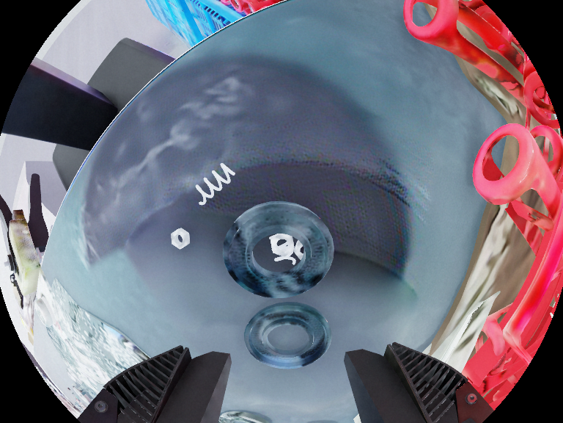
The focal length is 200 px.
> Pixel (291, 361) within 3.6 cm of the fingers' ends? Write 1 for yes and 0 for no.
1
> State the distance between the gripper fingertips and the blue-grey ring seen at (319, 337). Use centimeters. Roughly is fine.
2 cm
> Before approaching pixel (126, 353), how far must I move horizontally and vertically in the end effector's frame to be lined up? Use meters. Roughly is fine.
left by 0.13 m; down by 0.04 m
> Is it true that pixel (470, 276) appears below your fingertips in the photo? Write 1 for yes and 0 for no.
0
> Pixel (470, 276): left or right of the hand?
right
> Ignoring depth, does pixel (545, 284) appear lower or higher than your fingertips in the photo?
higher
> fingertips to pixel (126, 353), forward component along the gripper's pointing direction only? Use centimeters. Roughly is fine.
1 cm
